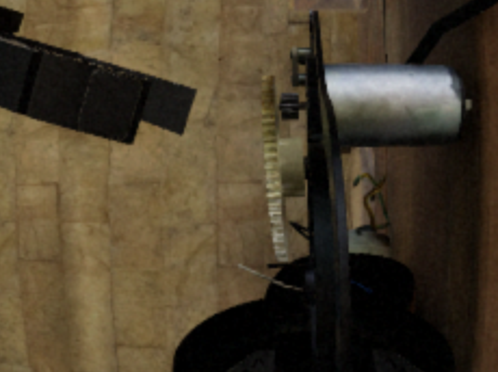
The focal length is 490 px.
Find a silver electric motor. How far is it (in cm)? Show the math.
Position in the image: (438, 98)
Endpoints: (398, 65), (398, 147)
Apparent size = 147 - 65 = 82 px
Actual size: about 3.4 cm
Depth = focal length * actual size / apparent size = 490 * 3.4 / 82 = 20.3 cm
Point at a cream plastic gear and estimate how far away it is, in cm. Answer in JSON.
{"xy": [286, 169], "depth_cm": 17.0}
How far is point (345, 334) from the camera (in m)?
0.093
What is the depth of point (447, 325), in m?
0.230
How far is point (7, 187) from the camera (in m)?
1.203
